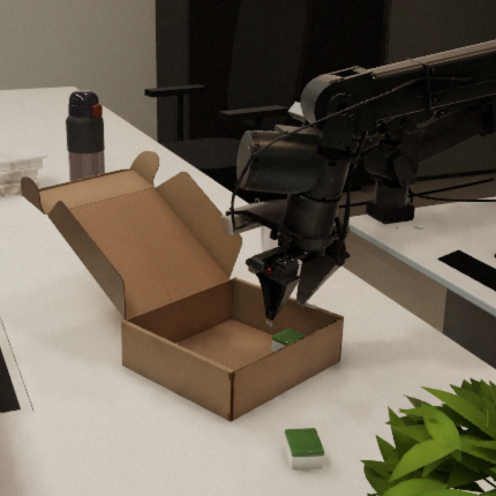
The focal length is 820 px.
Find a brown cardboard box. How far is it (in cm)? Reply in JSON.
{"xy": [228, 362], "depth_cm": 101.9}
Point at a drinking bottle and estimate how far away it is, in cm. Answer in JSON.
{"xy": [87, 158], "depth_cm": 165.8}
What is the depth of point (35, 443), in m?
0.855
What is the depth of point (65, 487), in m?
0.785
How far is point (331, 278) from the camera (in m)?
1.289
